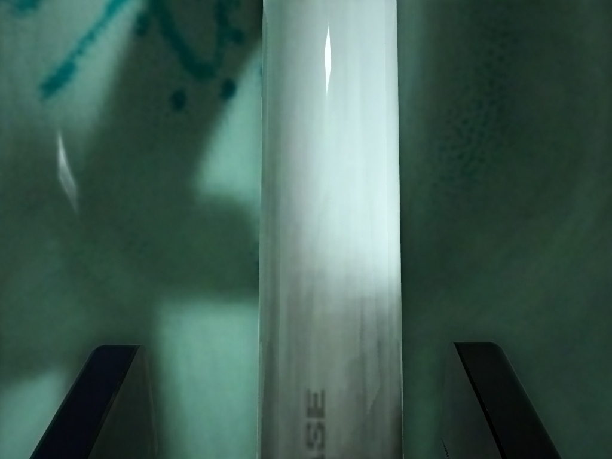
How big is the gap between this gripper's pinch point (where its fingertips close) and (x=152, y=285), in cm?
4.6

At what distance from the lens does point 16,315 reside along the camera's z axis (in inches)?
4.19

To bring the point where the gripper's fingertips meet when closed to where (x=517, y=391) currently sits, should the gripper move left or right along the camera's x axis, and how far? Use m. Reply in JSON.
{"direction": "right", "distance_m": 0.026}

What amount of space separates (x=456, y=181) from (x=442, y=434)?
50 millimetres

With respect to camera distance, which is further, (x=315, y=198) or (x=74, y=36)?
(x=74, y=36)

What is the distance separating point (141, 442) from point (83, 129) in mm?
58

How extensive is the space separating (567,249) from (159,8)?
8.5cm

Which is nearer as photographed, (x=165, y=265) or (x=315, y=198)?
(x=315, y=198)

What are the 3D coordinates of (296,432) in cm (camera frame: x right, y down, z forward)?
(-0.1, 2.3, 7.1)

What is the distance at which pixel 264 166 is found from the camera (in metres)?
0.08

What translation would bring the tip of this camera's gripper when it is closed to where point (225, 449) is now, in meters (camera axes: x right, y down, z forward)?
(-0.015, 0.017, 0.027)

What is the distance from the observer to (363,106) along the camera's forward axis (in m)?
0.08

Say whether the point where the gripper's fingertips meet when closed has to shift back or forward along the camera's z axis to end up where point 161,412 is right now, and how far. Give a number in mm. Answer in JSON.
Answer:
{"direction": "forward", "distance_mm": 27}

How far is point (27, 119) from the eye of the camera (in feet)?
0.35

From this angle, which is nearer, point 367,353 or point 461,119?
point 367,353

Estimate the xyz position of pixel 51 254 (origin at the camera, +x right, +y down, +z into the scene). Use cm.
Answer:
(-4.6, 0.5, 11.2)

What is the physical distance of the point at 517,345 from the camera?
0.12 meters

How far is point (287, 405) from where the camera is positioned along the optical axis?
7.2 cm

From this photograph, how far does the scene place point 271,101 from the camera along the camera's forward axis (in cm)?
7.9

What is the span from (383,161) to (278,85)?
17 mm

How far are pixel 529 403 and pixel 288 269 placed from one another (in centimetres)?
3.2

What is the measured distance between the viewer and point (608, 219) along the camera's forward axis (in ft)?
0.36

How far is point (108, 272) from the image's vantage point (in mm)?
118

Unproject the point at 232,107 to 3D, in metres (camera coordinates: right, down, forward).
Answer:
(-0.014, -0.023, 0.116)
